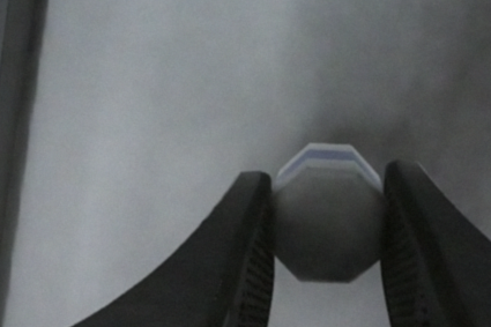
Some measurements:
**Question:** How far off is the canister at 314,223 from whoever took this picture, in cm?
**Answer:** 11.3 cm

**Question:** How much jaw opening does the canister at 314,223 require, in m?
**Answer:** 0.022 m

